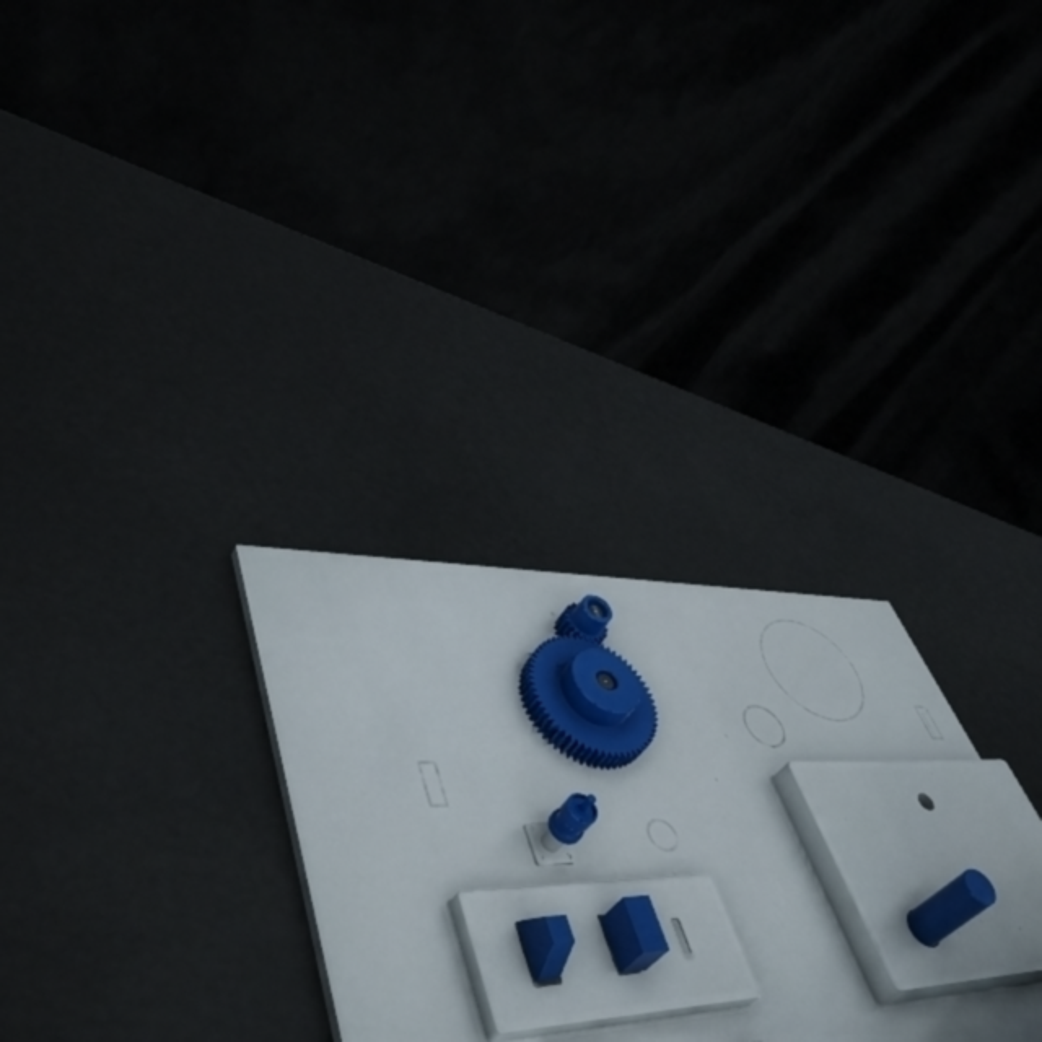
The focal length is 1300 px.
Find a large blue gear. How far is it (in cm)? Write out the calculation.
Location: (626, 726)
Opposite edges: (529, 658), (647, 747)
Apparent span = √((647 - 529)² + (747 - 658)²) = 148 px
True span ≈ 6.2 cm
Distance from the camera = focal length · true span / apparent span = 1300 · 6.2 / 148 = 54.5 cm
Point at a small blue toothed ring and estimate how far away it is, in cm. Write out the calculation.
Location: (588, 627)
Opposite edges: (579, 637), (589, 594)
Apparent span = √((589 - 579)² + (637 - 594)²) = 44 px
True span ≈ 1.9 cm
Distance from the camera = focal length · true span / apparent span = 1300 · 1.9 / 44 = 56.1 cm
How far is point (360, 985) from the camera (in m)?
0.421
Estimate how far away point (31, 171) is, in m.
0.639
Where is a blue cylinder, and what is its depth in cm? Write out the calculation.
Location: (938, 917)
Opposite edges: (913, 934), (988, 880)
Apparent span = √((988 - 913)² + (934 - 880)²) = 92 px
True span ≈ 3.9 cm
Distance from the camera = focal length · true span / apparent span = 1300 · 3.9 / 92 = 55.1 cm
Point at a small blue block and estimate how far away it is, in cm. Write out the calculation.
Location: (538, 941)
Opposite edges: (541, 916), (559, 976)
Apparent span = √((559 - 541)² + (976 - 916)²) = 63 px
True span ≈ 2.2 cm
Distance from the camera = focal length · true span / apparent span = 1300 · 2.2 / 63 = 45.4 cm
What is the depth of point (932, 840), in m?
0.585
